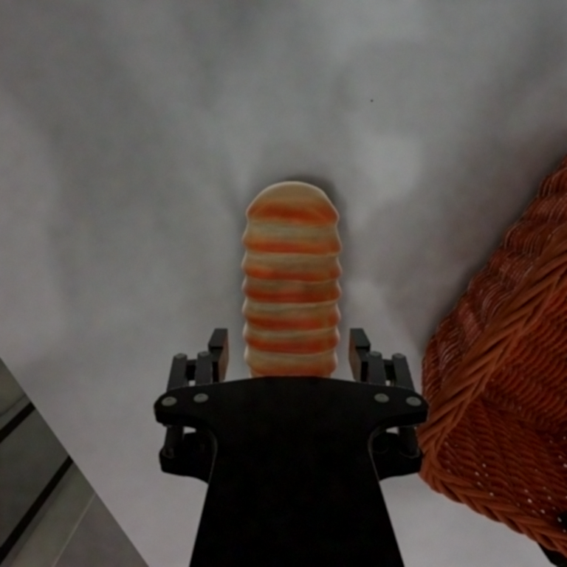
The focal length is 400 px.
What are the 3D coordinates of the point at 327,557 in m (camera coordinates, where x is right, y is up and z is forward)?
(0.009, -0.054, 0.079)

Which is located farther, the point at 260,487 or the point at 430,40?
the point at 430,40

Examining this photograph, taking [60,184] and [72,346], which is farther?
[72,346]

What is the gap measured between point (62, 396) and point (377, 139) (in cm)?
29.7

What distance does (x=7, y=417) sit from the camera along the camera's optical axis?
39.9 centimetres

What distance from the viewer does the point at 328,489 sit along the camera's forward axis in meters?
0.095

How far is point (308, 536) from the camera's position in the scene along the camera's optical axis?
8.3 cm

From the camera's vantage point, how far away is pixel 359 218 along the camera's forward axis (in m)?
0.269

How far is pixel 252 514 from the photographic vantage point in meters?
0.088

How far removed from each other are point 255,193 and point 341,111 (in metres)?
0.075

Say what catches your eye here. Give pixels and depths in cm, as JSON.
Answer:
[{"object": "long bread", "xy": [291, 211], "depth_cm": 22.6}]

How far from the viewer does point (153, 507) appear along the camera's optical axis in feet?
1.114

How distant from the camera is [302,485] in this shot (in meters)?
0.096

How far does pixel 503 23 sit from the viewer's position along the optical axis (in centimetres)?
23.7

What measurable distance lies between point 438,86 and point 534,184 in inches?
3.60

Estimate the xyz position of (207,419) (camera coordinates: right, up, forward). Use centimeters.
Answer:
(-2.3, -4.1, 12.1)

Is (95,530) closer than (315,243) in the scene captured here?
No

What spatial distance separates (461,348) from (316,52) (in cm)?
19.7
